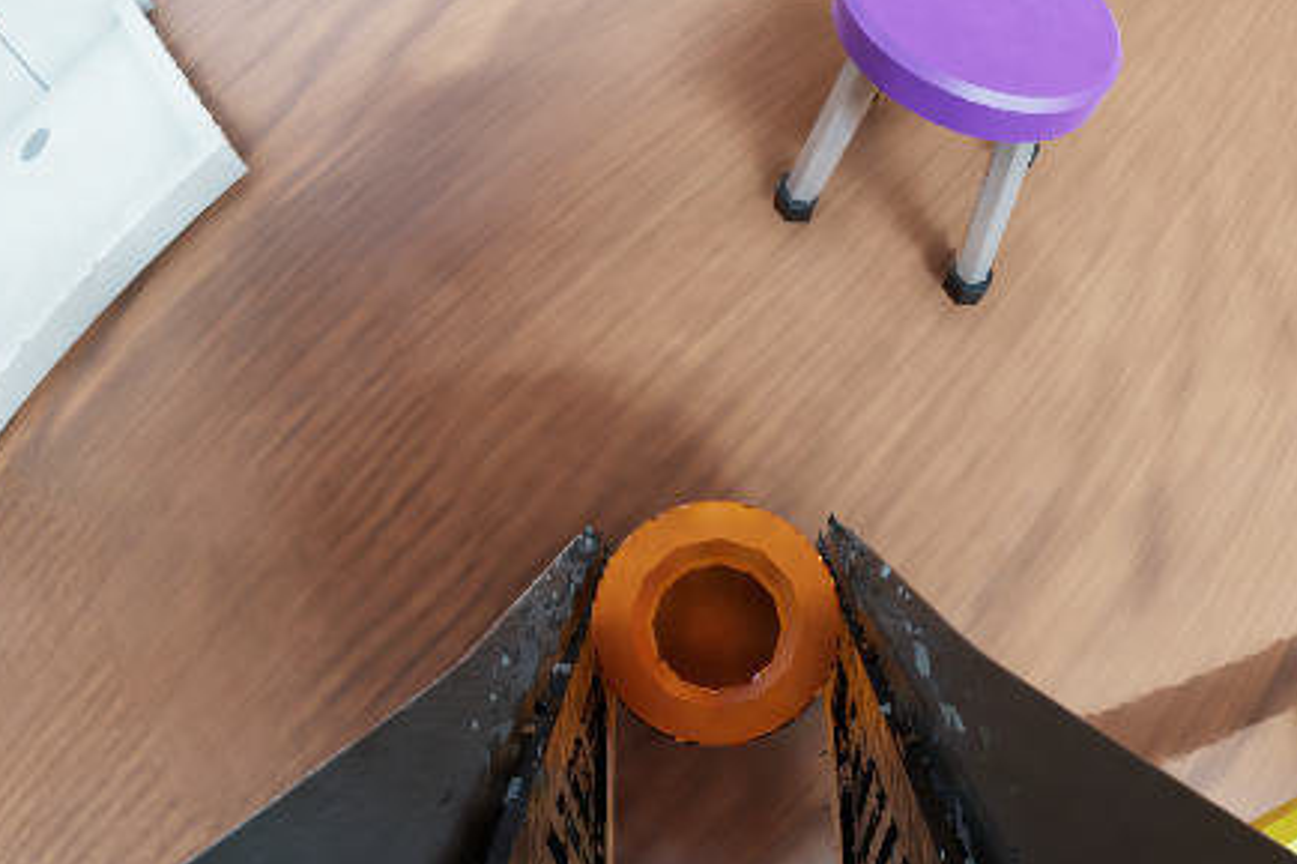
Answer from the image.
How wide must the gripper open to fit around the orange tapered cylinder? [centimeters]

2.5 cm

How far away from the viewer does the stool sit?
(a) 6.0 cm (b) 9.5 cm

b

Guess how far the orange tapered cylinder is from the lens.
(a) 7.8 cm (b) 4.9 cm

a

